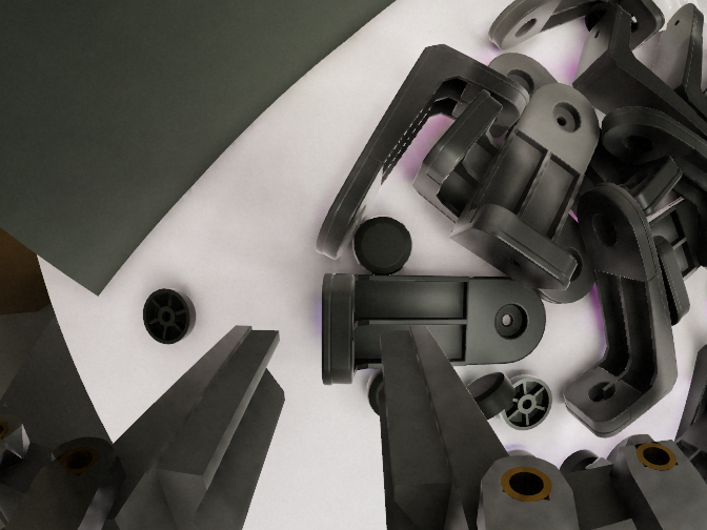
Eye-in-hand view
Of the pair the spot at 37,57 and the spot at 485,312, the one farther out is the spot at 485,312.
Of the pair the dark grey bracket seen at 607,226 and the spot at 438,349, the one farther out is the dark grey bracket seen at 607,226.
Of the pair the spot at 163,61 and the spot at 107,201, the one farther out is the spot at 107,201.
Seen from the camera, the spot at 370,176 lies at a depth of 12.2 cm.
